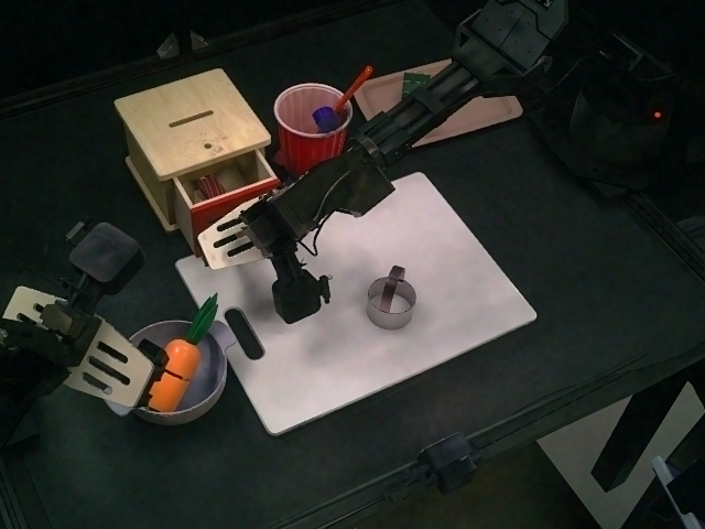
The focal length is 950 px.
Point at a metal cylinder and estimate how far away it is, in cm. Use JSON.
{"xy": [398, 278], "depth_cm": 107.4}
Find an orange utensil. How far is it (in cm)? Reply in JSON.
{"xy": [365, 73], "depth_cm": 113.8}
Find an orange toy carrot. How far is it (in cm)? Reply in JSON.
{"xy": [182, 353], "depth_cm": 100.8}
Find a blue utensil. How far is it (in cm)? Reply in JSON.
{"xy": [323, 118], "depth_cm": 112.3}
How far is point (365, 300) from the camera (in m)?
1.144
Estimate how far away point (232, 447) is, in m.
1.016
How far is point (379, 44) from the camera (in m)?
1.463
